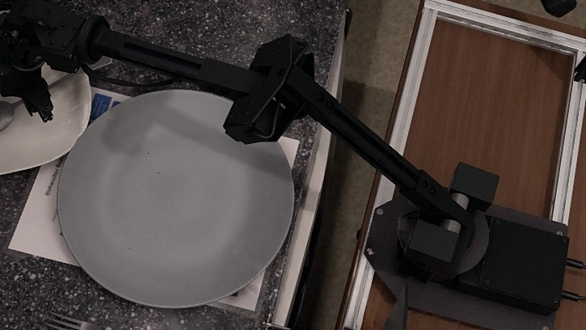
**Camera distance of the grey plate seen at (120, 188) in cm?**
103.0

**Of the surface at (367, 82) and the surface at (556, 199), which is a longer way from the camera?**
surface at (367, 82)

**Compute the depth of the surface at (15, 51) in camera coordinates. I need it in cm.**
91.5

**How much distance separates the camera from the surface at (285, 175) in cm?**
104.4

